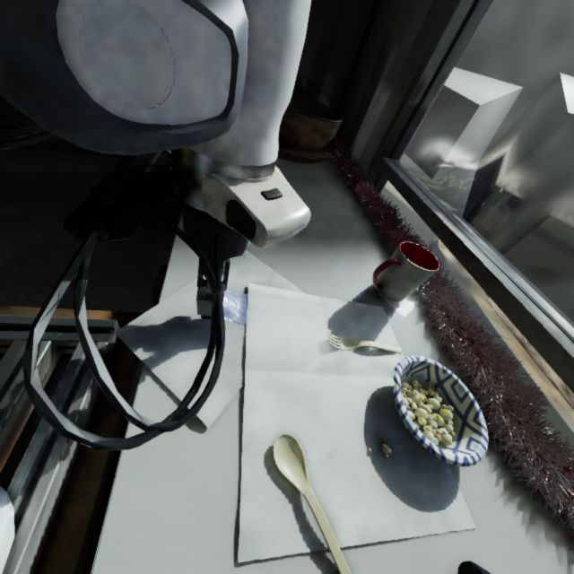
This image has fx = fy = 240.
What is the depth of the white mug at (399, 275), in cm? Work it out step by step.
True span ≈ 13.2 cm
Edge pixels: (380, 295), (426, 249)
Span in pixels = sqrt((426 - 380)^2 + (295 - 249)^2) = 65 px
Depth = focal length * true span / span in pixels = 240 * 13.2 / 65 = 48.7 cm
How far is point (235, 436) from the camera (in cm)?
28.8
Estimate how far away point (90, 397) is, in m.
0.30
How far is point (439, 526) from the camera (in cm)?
28.2
